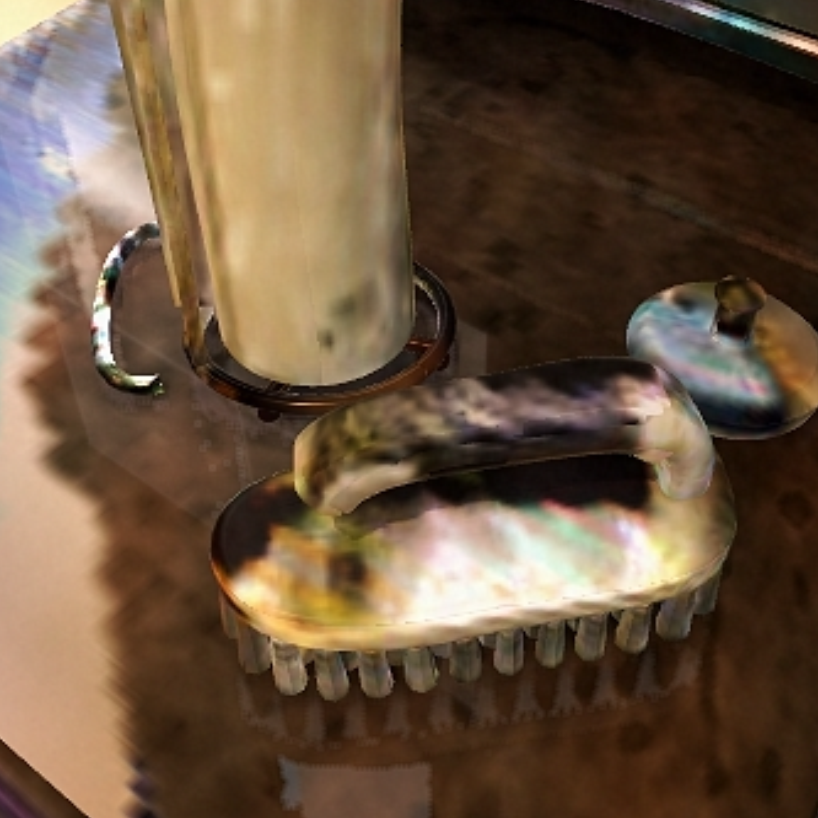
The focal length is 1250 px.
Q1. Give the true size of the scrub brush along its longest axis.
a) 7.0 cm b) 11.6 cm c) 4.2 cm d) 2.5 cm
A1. b)

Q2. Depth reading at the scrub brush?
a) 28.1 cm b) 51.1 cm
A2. a)

